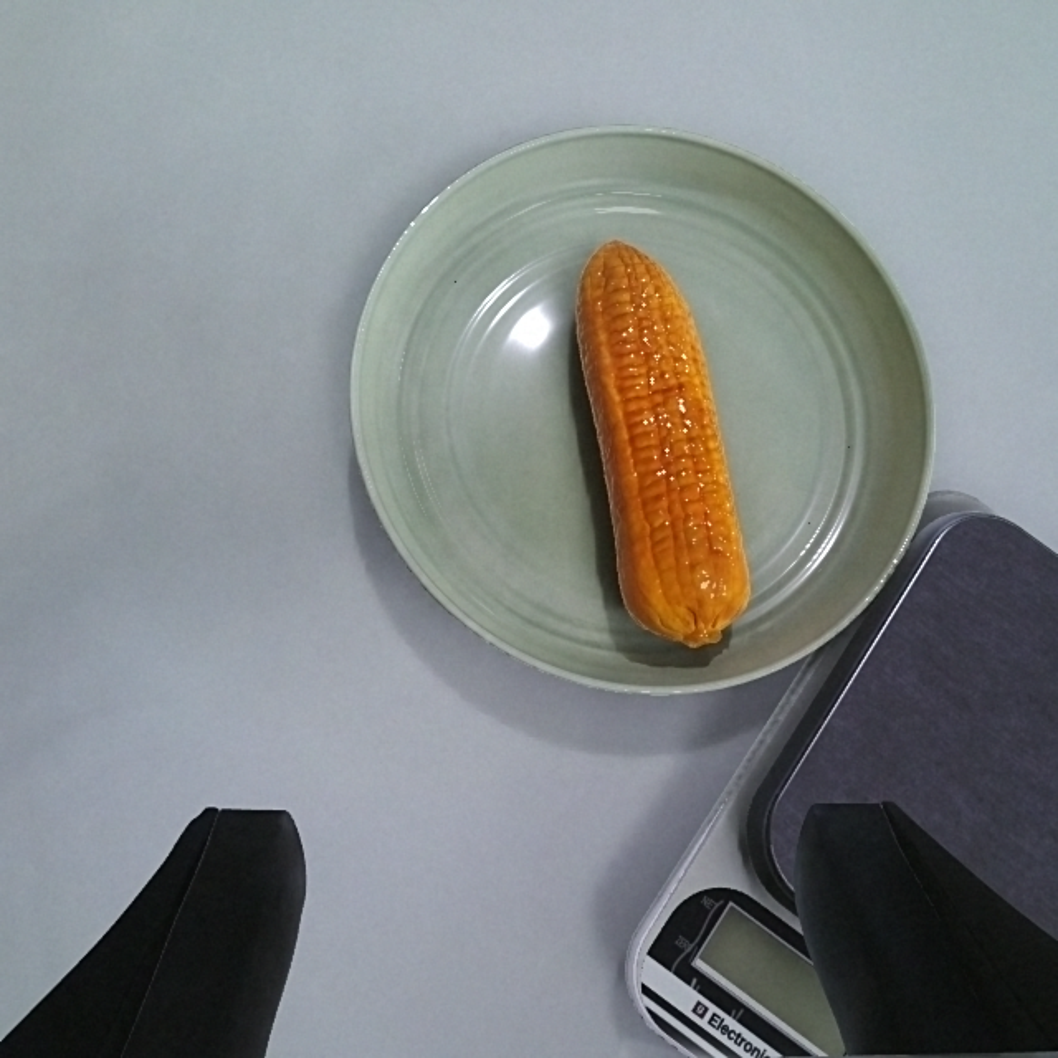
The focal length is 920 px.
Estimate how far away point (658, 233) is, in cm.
33.5
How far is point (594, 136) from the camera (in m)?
0.316
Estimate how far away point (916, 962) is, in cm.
10.3
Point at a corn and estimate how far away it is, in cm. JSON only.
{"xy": [681, 533], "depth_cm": 27.2}
